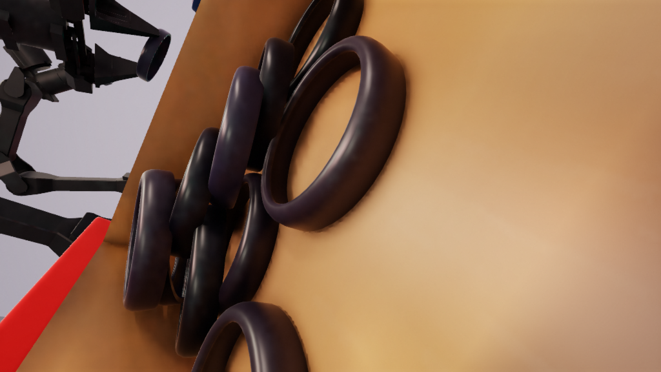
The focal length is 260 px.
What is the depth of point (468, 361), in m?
0.04
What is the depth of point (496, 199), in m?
0.05
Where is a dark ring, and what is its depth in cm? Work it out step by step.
Position in the image: (150, 51)
Edges: (141, 78), (165, 30)
Size in the image = sqrt((165 - 141)^2 + (78 - 30)^2) = 54 px
True size ≈ 7.7 cm
Depth = focal length * true size / size in the image = 260 * 7.7 / 54 = 37.1 cm
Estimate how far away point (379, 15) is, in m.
0.12
